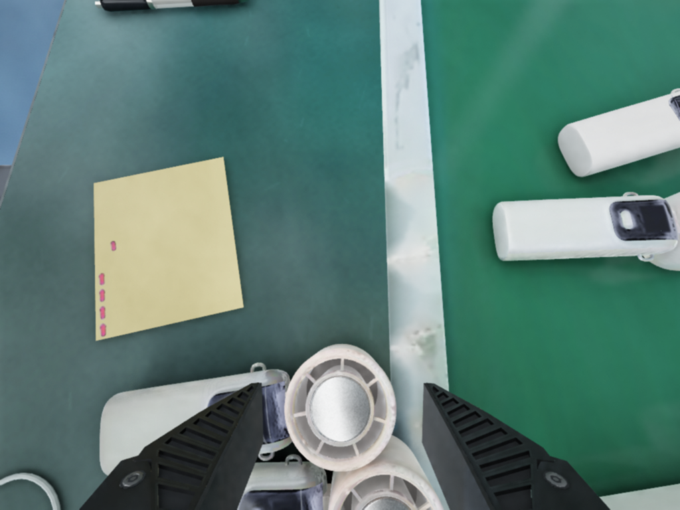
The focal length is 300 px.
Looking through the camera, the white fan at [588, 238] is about 199 mm away.
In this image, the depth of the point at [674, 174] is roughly 249 mm.
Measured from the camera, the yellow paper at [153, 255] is 218 mm away.
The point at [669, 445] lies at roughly 199 mm from the camera.
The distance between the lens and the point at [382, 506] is 133 mm.
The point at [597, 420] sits 202 mm from the camera.
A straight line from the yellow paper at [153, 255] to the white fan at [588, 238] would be 304 mm long.
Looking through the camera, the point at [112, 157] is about 240 mm away.
